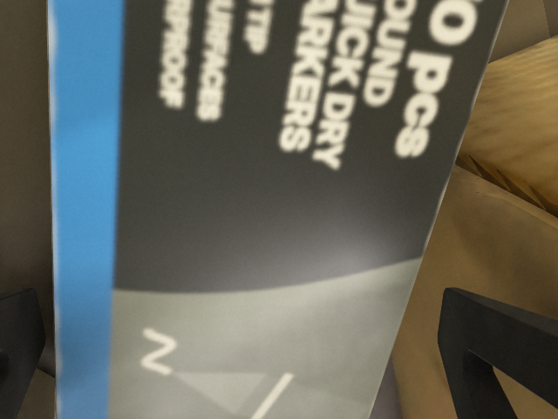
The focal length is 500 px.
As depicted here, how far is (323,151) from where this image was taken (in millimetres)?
93

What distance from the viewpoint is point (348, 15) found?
0.083 m

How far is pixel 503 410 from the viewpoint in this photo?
91mm

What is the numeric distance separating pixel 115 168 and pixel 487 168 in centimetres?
7.4

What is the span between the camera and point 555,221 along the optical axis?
3.42 inches

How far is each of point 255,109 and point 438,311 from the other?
0.090 meters

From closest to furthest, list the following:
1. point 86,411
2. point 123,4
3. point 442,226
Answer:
point 123,4 < point 86,411 < point 442,226

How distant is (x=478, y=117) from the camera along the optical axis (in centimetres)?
12.8

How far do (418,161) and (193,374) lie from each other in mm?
66

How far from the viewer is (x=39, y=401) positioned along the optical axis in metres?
0.154

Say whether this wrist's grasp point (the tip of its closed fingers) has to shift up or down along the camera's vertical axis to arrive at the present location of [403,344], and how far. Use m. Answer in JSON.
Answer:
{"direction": "down", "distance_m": 0.028}

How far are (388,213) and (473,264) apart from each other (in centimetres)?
2.7

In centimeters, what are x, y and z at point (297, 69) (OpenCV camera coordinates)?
(0.3, -2.4, 8.5)

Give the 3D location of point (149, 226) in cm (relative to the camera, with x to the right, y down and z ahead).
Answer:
(-2.3, 0.3, 8.9)

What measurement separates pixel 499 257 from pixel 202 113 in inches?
2.65

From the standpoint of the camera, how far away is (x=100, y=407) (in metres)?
0.105

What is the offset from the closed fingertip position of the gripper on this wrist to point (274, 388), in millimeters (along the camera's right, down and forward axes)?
(7, 19, 7)

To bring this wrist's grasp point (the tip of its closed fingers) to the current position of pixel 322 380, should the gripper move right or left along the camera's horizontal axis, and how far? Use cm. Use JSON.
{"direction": "right", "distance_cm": 1.9}

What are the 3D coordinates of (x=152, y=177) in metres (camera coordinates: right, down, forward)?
(-0.022, -0.005, 0.085)

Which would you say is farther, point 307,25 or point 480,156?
point 480,156

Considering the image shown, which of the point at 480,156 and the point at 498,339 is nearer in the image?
the point at 498,339

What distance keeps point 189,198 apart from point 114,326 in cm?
3.0

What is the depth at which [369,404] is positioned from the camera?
0.132m

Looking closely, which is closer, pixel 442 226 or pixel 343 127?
pixel 343 127

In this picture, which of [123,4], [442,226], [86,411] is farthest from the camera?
[442,226]

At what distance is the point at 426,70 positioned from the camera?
0.302 ft

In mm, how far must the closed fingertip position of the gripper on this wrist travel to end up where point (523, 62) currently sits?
117
